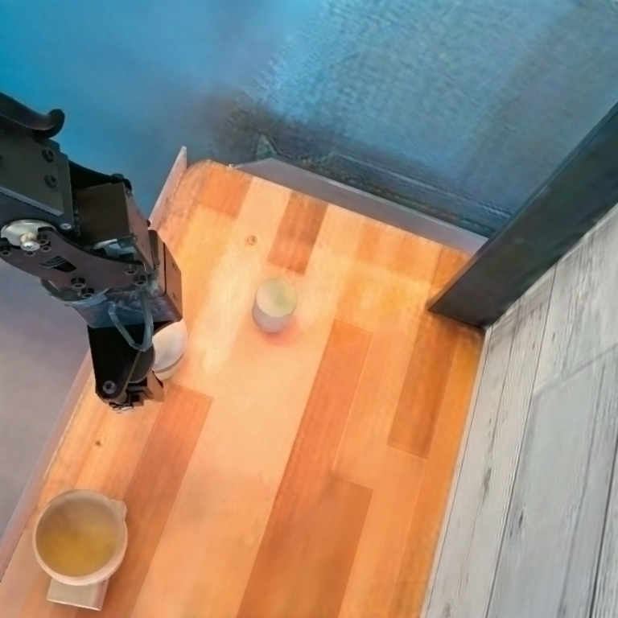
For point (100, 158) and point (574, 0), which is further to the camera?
point (100, 158)

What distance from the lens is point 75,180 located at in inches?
13.60

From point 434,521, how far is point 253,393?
14.5 centimetres

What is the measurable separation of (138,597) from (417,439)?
0.205 m

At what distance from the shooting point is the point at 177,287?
1.323 feet

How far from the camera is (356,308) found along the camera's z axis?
0.592m

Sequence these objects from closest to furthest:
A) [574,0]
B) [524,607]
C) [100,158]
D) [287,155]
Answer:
[524,607] < [574,0] < [287,155] < [100,158]

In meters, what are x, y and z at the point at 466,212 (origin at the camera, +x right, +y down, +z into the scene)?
(0.133, -0.081, 0.698)

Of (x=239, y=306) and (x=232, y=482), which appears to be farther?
(x=239, y=306)

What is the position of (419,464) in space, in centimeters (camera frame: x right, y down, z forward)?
(7.4, 10.4, 55.6)

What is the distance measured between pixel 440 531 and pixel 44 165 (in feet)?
1.180

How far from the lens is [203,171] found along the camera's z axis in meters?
0.614

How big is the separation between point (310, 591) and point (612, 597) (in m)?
0.255

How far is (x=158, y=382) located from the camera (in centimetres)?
45.0

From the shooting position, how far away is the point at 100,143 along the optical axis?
78.4 cm

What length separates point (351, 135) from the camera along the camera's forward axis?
65.2cm

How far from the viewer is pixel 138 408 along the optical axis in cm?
54.0
